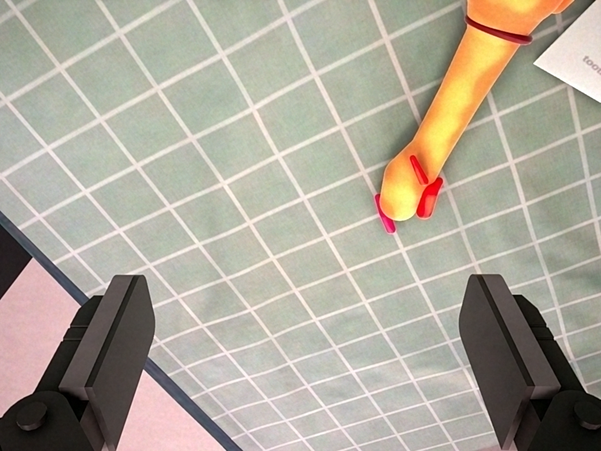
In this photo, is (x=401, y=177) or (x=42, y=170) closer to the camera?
(x=401, y=177)

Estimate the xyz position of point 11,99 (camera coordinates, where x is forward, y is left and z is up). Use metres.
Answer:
(0.316, 0.189, 0.082)

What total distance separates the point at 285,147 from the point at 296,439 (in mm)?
340

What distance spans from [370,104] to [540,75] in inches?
4.20

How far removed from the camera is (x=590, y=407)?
88 millimetres

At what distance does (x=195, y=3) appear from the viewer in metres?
0.283

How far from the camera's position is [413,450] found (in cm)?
53.2

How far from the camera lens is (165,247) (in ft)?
1.253

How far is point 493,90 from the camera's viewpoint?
0.310 metres

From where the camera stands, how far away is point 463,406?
0.488 metres

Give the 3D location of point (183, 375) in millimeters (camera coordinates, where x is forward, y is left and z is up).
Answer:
(466, 112, -143)

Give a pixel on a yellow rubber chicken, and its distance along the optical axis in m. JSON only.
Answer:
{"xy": [432, 143], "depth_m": 0.299}

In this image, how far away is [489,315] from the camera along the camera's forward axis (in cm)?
11.4

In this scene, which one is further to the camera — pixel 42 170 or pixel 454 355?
pixel 454 355

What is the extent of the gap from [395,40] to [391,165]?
7.7 centimetres

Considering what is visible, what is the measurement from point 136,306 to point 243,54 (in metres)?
0.218

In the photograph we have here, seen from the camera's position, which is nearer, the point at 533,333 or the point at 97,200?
the point at 533,333

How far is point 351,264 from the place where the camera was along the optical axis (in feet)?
1.278
